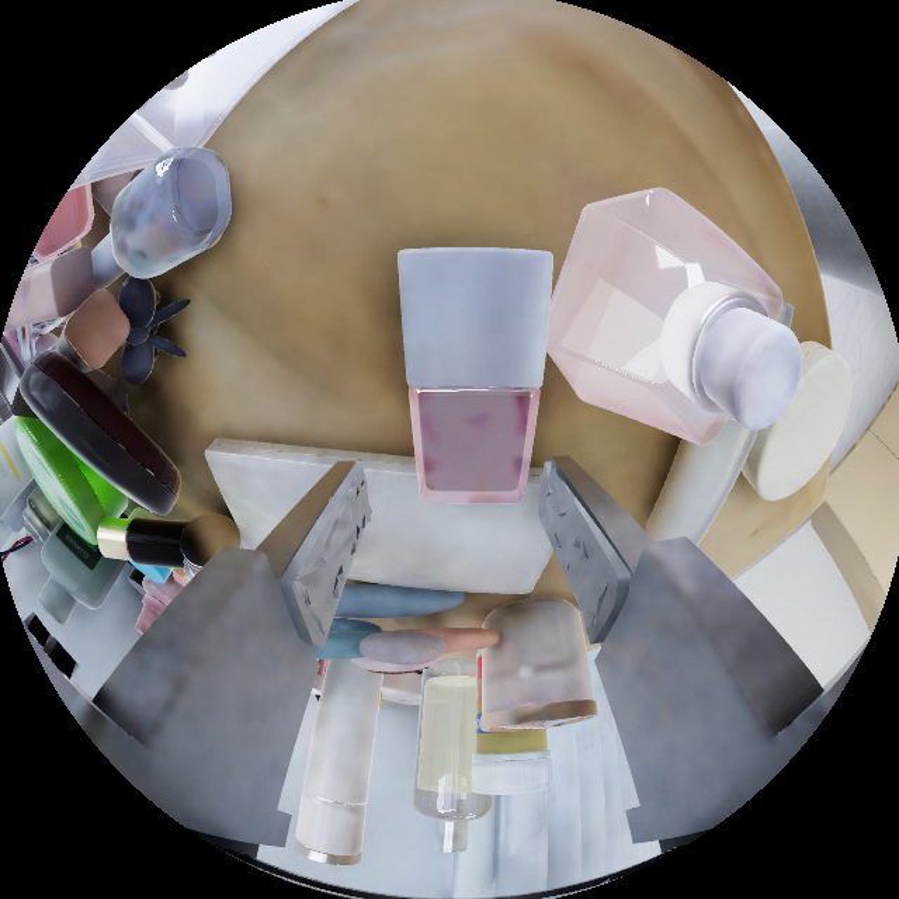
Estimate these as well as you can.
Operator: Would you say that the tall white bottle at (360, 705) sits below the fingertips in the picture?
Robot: yes
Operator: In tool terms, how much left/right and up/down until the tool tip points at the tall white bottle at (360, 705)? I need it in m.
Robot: 0.062 meters to the left and 0.186 meters down
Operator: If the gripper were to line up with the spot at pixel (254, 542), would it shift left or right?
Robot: left
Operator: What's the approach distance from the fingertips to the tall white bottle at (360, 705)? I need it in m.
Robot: 0.025 meters
